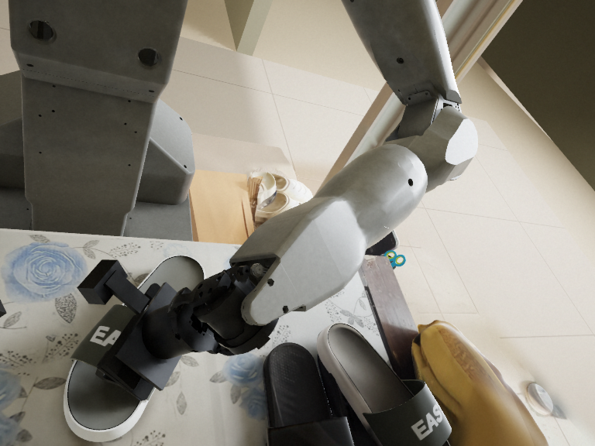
Which lies at a shorter distance from the camera: the surface at [158, 190] or the surface at [388, 56]?

The surface at [388, 56]

Please report the distance between the lens and the surface at [108, 123].

0.694 m

Range to the black slide sandal at pixel [294, 389]?

0.651 m

what's the real distance the black slide sandal at pixel [294, 389] to the surface at [158, 190]

0.623 m

distance camera the surface at [442, 143]

0.604 m

From where this photo was taken, how far away is the surface at [84, 145]?

0.718 m

